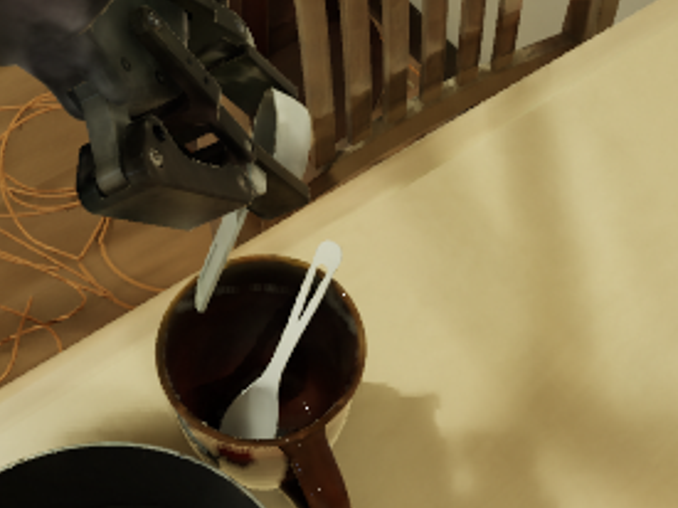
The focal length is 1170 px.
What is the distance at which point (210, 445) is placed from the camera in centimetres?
59.8

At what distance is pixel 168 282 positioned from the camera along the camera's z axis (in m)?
1.614

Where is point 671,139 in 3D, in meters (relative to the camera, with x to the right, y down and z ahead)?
(0.235, -0.081, 0.809)

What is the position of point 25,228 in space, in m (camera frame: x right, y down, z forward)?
(-0.422, -0.035, 1.648)

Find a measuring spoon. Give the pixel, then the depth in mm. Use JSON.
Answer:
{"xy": [272, 129], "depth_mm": 475}

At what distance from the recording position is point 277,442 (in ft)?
1.856

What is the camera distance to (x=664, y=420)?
2.297 feet

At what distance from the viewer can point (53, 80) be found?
14.08 inches

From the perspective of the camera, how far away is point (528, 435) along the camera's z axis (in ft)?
2.271

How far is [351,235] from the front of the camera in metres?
0.758

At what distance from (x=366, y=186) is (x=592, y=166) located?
15.8 cm

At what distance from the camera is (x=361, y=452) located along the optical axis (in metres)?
0.683
